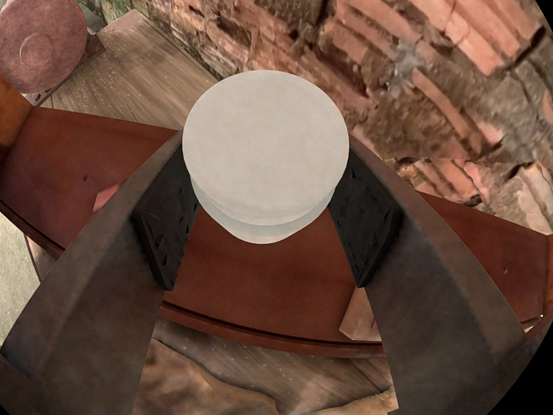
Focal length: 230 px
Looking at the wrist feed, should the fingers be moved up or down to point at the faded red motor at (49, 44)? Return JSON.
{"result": "up"}
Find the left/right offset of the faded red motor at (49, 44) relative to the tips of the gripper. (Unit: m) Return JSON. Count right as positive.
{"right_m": -0.221}
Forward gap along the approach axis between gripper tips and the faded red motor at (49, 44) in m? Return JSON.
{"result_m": 0.126}
